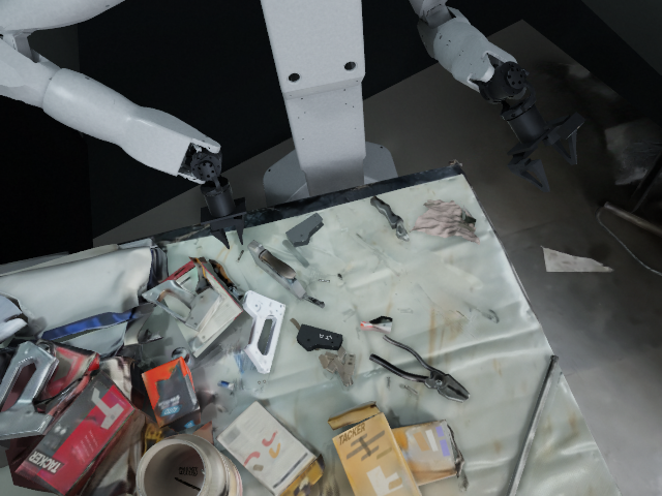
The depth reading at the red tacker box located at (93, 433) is 974 mm.
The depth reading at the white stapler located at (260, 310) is 1186 mm.
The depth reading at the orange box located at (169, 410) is 1067 mm.
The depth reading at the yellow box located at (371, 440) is 1022 mm.
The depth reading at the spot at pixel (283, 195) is 1929 mm.
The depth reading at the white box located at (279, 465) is 1041 mm.
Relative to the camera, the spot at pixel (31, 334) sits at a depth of 1176 mm.
